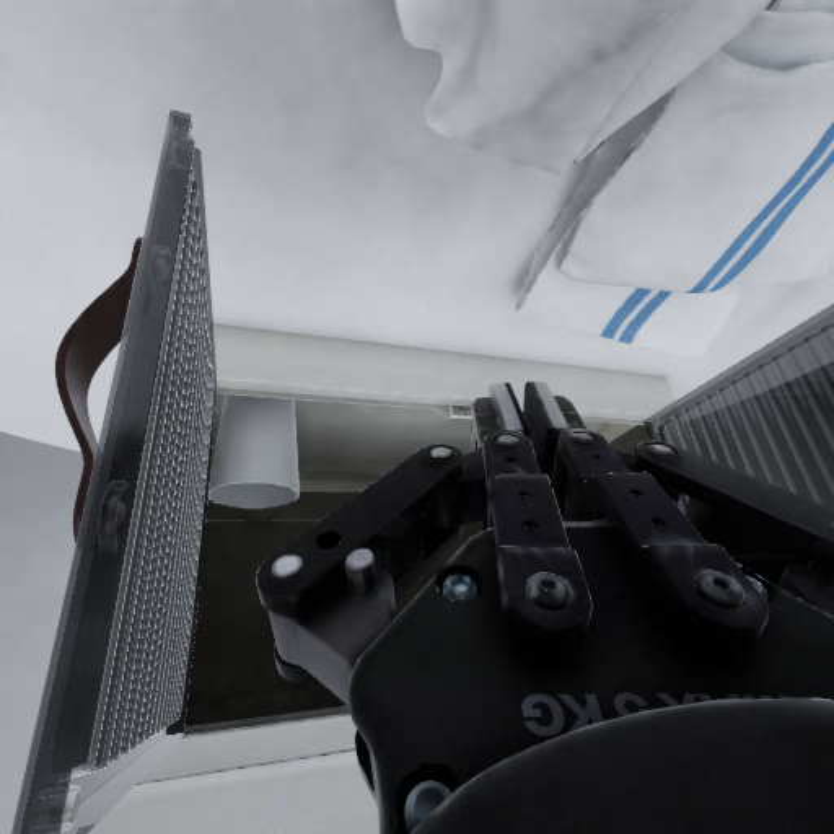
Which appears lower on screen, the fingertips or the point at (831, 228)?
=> The fingertips.
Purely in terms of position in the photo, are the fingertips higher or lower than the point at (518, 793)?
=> Higher.
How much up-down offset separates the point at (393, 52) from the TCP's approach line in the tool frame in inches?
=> 4.7 inches up.
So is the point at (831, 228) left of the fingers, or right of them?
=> Right.
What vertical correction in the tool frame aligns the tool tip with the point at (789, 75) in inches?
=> 4.1 inches up.
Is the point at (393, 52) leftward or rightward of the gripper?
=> Left.
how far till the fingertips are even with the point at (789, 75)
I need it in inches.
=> Approximately 1.9 inches.
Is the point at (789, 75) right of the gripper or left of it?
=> Right.
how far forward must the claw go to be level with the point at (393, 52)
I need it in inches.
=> Approximately 3.7 inches.
